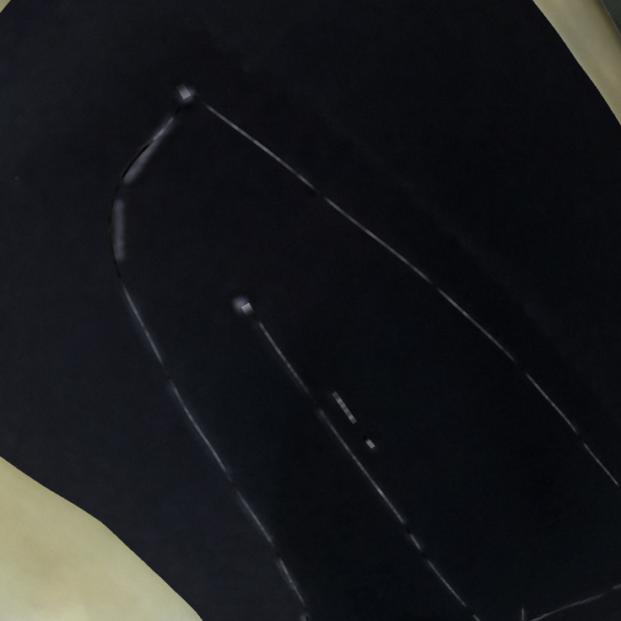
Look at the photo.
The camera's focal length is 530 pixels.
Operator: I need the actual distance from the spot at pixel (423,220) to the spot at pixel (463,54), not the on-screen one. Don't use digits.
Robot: Sixty-nine millimetres.
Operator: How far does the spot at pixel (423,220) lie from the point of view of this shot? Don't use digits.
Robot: One hundred ninety-three millimetres.
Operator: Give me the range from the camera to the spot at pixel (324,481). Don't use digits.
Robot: Two hundred three millimetres.
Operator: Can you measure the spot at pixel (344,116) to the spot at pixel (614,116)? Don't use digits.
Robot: One hundred twenty-four millimetres.
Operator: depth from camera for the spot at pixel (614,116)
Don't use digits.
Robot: One hundred ninety-eight millimetres.
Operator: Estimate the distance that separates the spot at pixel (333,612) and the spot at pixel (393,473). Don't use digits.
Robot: Seventy-four millimetres.
